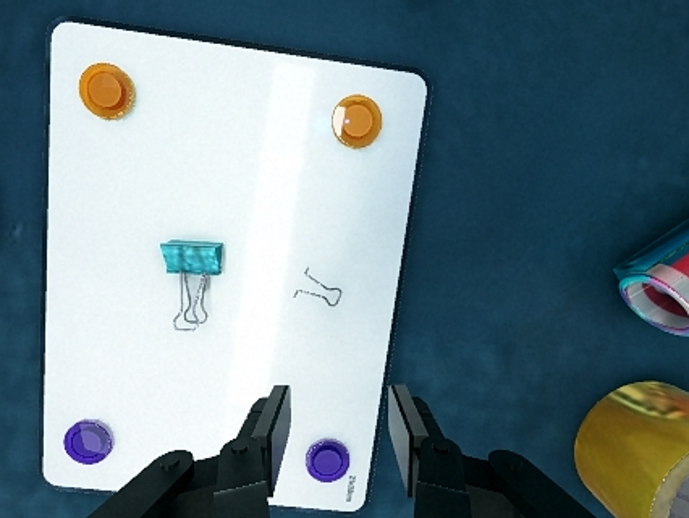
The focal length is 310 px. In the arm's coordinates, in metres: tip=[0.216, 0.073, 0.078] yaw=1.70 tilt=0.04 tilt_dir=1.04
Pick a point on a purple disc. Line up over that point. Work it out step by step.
Purple disc: at (329, 465)
Where the gripper would land: (336, 345)
Offset right in the picture ≈ -0.005 m
Offset up in the picture ≈ -0.082 m
Picture right, in the arm's axes = (cos(yaw), sin(yaw)) = (cos(1.70), sin(1.70)) = (-0.129, 0.992)
Picture up, in the arm's axes = (-sin(yaw), cos(yaw)) = (-0.992, -0.129)
Move = offset right × picture right + offset up × picture up = -0.005 × (-0.129, 0.992) + (-0.082) × (-0.992, -0.129) = (0.082, 0.006) m
New position = tip + move = (0.216, 0.073) + (0.082, 0.006) = (0.298, 0.079) m
Distance to move = √(0.082² + 0.006²) = 0.082 m
Lined up before the move (within 0.02 m)? 0.082 ≥ 0.02, so no
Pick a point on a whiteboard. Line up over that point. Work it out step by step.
Whiteboard: at (196, 133)
Where the gripper would land: (336, 345)
Offset right in the picture ≈ -0.084 m
Offset up in the picture ≈ 0.134 m
Picture right, in the arm's axes = (cos(yaw), sin(yaw)) = (cos(1.70), sin(1.70)) = (-0.129, 0.992)
Picture up, in the arm's axes = (-sin(yaw), cos(yaw)) = (-0.992, -0.129)
Move = offset right × picture right + offset up × picture up = -0.084 × (-0.129, 0.992) + 0.134 × (-0.992, -0.129) = (-0.122, -0.101) m
New position = tip + move = (0.216, 0.073) + (-0.122, -0.101) = (0.094, -0.028) m
Distance to move = √((-0.122)² + (-0.101)²) = 0.158 m
Lined up before the move (within 0.02 m)? 0.158 ≥ 0.02, so no
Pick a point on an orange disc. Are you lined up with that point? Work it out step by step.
Orange disc: at (359, 110)
Where the gripper would land: (336, 345)
Offset right in the picture ≈ 0.014 m
Offset up in the picture ≈ 0.146 m
Picture right, in the arm's axes = (cos(yaw), sin(yaw)) = (cos(1.70), sin(1.70)) = (-0.129, 0.992)
Picture up, in the arm's axes = (-sin(yaw), cos(yaw)) = (-0.992, -0.129)
Move = offset right × picture right + offset up × picture up = 0.014 × (-0.129, 0.992) + 0.146 × (-0.992, -0.129) = (-0.147, -0.005) m
New position = tip + move = (0.216, 0.073) + (-0.147, -0.005) = (0.069, 0.068) m
Distance to move = √((-0.147)² + (-0.005)²) = 0.147 m
Lined up (within 0.02 m)? 0.147 ≥ 0.02, so no
